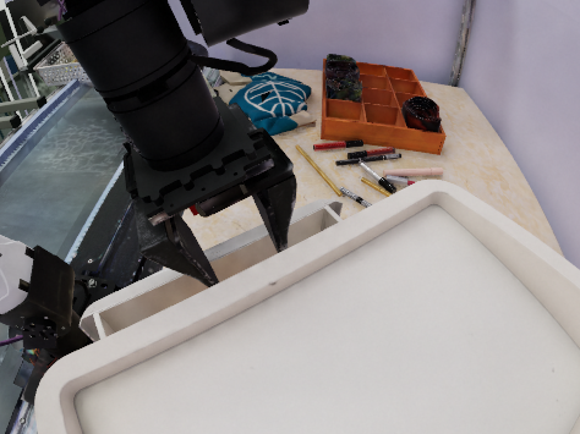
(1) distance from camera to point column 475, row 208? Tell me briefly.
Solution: Estimated at 19.8 centimeters.
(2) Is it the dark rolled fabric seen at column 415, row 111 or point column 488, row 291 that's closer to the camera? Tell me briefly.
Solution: Looks like point column 488, row 291.
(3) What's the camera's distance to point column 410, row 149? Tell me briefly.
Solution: The camera is 68.0 centimeters from point column 410, row 149.
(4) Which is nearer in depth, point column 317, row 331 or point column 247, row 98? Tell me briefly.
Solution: Should be point column 317, row 331.
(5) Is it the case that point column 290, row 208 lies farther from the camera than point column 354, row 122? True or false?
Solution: false
